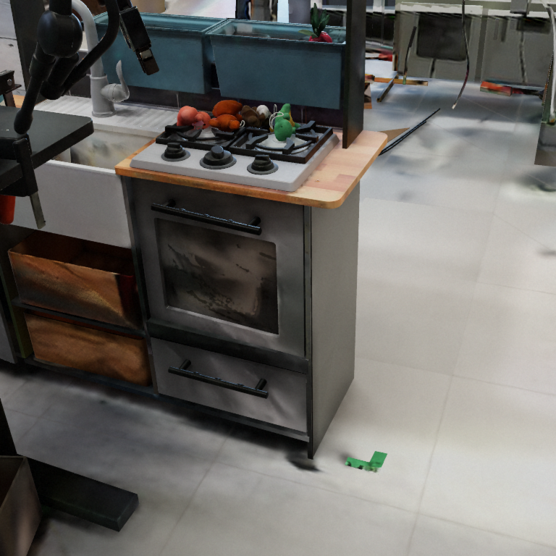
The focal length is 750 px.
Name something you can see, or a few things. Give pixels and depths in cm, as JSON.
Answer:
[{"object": "gray faucet lever", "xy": [117, 92], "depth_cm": 142.6}, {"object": "green plush toy", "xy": [283, 116], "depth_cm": 126.9}, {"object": "pink plush toy", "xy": [186, 114], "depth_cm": 128.8}, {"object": "oven drawer", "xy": [228, 381], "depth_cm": 139.7}, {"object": "stove", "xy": [221, 163], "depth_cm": 120.8}, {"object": "orange plush toy", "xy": [227, 121], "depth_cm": 128.9}]

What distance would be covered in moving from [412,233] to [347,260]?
821mm

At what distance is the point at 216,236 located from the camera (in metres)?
1.29

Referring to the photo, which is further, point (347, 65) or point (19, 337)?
point (19, 337)

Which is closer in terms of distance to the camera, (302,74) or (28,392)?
(302,74)

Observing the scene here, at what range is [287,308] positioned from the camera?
1290 mm

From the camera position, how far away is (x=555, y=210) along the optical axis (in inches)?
90.36

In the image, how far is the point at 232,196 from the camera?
4.012 feet

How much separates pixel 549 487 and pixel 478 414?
0.708 ft

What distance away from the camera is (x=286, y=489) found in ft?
4.59

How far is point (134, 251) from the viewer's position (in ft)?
4.47

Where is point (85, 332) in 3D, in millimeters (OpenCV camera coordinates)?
(-397, 113, 1545)

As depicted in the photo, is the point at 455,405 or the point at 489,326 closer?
the point at 455,405

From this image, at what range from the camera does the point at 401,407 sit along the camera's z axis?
1576 millimetres

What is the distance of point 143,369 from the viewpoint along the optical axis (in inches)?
60.41

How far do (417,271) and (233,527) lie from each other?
94.8cm

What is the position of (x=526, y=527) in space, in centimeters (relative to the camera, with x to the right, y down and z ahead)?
(43.4, 43.5, 130.9)

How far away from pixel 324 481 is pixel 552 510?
0.41m
